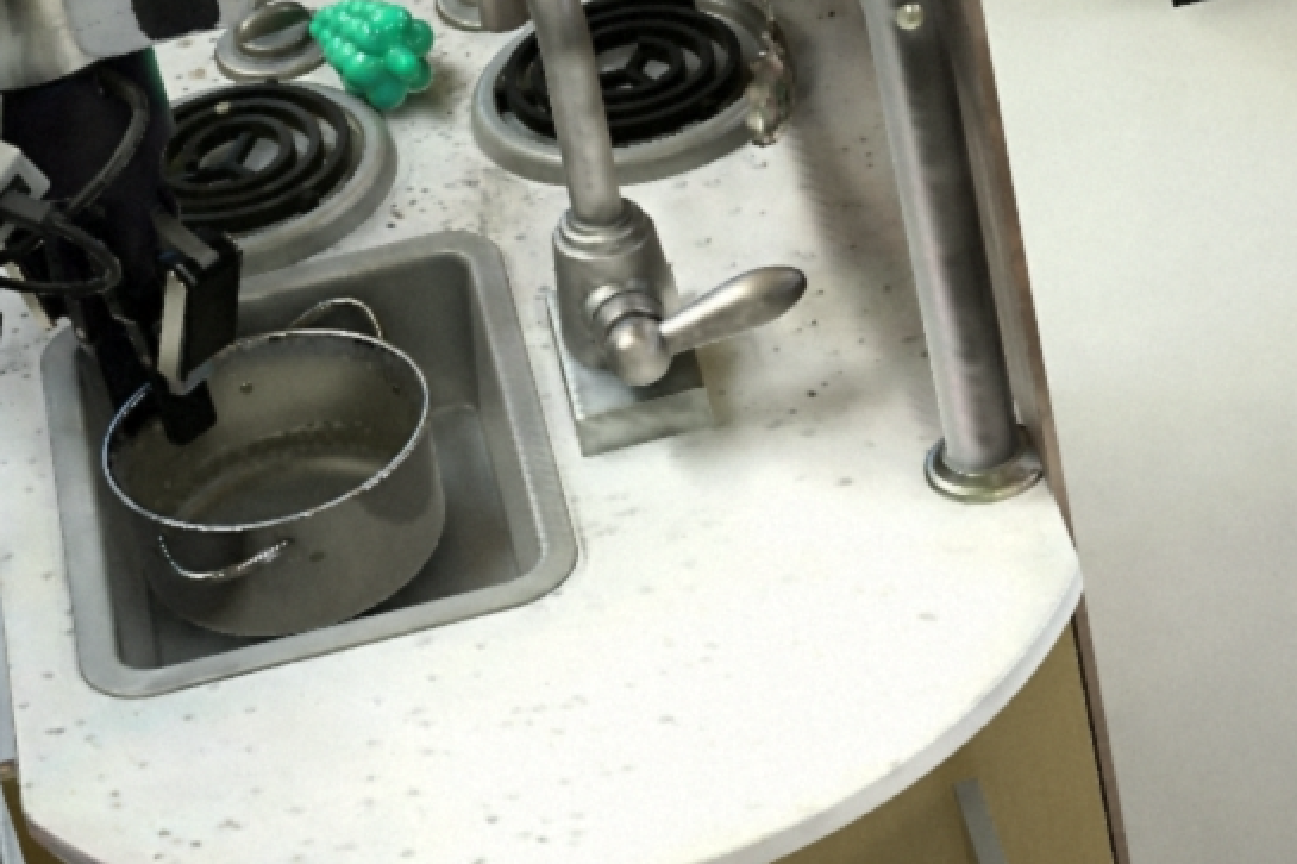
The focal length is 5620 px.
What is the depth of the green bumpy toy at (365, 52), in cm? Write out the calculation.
Physical size ≈ 4.2 cm
Edges: (335, 71), (423, 19)
Apparent size = sqrt((423 - 335)^2 + (71 - 19)^2) = 102 px
Depth = focal length * physical size / apparent size = 5620 * 4.2 / 102 = 231.4 cm
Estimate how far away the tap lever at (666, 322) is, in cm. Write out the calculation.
Physical size ≈ 7.1 cm
Edges: (604, 354), (777, 266)
Apparent size = sqrt((777 - 604)^2 + (354 - 266)^2) = 194 px
Depth = focal length * physical size / apparent size = 5620 * 7.1 / 194 = 205.7 cm
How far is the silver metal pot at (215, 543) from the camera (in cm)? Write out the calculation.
Physical size ≈ 12.1 cm
Edges: (138, 545), (430, 419)
Apparent size = sqrt((430 - 138)^2 + (545 - 419)^2) = 318 px
Depth = focal length * physical size / apparent size = 5620 * 12.1 / 318 = 213.8 cm
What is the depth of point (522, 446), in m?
2.11
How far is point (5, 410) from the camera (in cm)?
219.2
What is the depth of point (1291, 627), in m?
2.86
